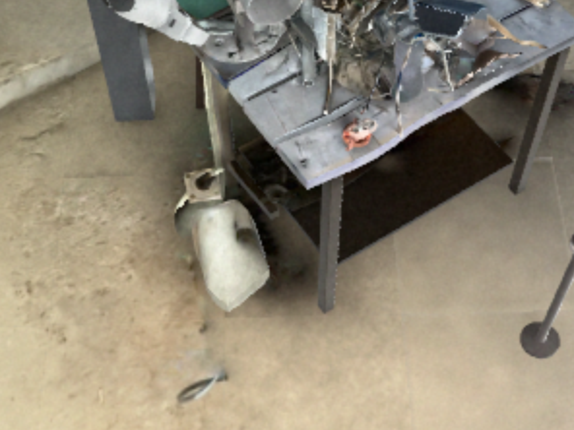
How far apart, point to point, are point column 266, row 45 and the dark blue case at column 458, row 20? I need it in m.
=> approximately 0.5 m
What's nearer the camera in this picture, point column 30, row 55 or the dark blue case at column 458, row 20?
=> the dark blue case at column 458, row 20
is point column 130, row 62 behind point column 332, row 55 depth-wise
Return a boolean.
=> true
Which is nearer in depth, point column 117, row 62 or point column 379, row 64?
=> point column 379, row 64
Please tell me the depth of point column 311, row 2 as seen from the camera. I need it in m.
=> approximately 2.8 m
